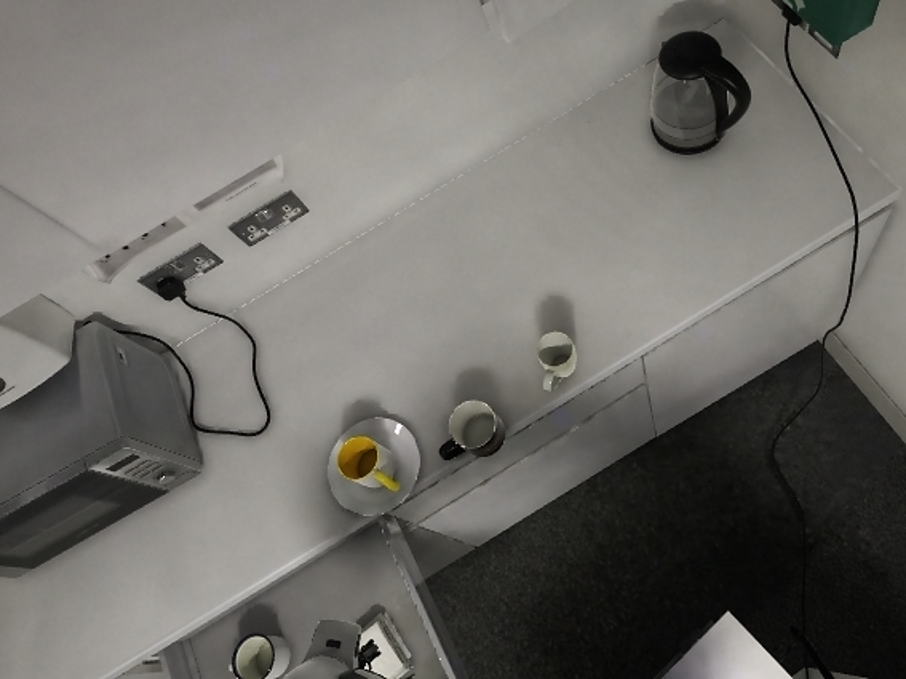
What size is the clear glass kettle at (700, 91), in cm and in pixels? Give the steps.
Actual size: about 23.4 cm
Edge pixels: (700, 32), (700, 144)
Size in the image = 144 - 32 = 112 px
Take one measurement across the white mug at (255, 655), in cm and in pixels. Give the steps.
Actual size: about 11.1 cm
Edge pixels: (233, 655), (290, 655)
Size in the image = 290 - 233 = 57 px
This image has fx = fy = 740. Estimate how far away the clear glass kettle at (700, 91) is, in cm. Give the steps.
Depth = focal length * actual size / size in the image = 740 * 23.4 / 112 = 154.6 cm
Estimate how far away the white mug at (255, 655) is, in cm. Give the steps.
Depth = focal length * actual size / size in the image = 740 * 11.1 / 57 = 144.1 cm
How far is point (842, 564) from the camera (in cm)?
200.6
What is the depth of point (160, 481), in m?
1.435
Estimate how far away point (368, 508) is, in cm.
141.4
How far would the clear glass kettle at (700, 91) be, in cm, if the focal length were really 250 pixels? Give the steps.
Depth = focal length * actual size / size in the image = 250 * 23.4 / 112 = 52.2 cm
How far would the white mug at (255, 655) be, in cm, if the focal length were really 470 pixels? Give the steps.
Depth = focal length * actual size / size in the image = 470 * 11.1 / 57 = 91.5 cm
